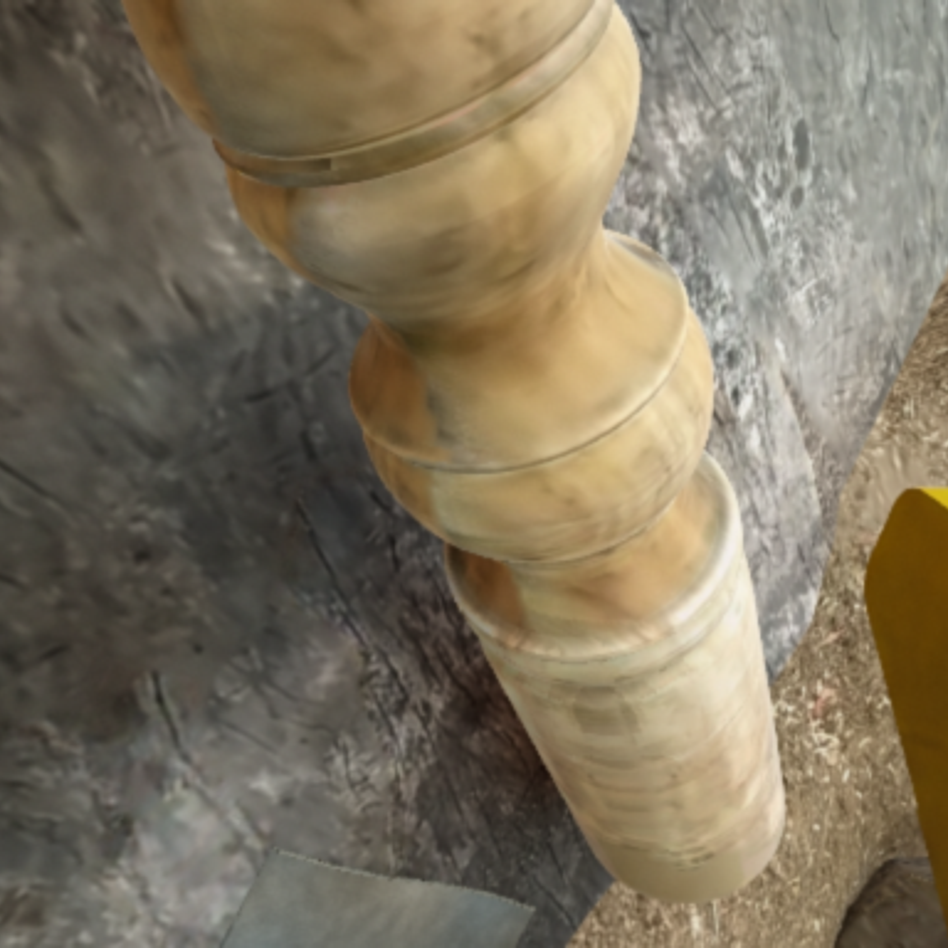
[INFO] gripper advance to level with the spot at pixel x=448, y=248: 72 mm
